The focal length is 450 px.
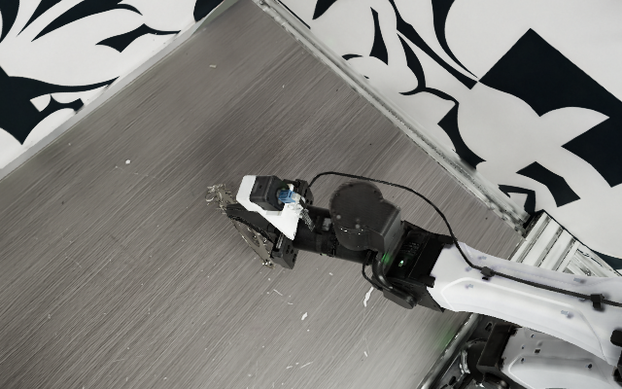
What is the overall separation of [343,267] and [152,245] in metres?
0.32

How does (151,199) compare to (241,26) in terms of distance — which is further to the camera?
(241,26)

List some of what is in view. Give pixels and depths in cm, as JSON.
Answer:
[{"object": "keyring", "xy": [260, 249], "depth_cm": 67.8}]

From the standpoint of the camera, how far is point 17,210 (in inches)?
27.88

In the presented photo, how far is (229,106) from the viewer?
823mm

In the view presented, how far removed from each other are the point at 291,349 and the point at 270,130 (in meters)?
0.38

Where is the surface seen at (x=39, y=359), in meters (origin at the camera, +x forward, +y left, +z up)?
(0.651, 0.389, -0.236)

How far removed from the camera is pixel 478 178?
911 millimetres

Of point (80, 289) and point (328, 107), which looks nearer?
point (80, 289)

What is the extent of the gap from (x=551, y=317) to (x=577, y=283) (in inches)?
1.47

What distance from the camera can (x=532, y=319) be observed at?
0.41m

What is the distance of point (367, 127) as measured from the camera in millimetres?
859

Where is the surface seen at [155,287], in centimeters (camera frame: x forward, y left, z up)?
(70.8, 24.2, -14.5)

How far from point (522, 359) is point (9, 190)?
0.78 metres

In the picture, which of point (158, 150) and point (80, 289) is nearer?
point (80, 289)

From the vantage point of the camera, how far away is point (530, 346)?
1.808 feet

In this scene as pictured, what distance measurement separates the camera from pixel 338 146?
2.746 feet

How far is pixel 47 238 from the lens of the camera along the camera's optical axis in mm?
702
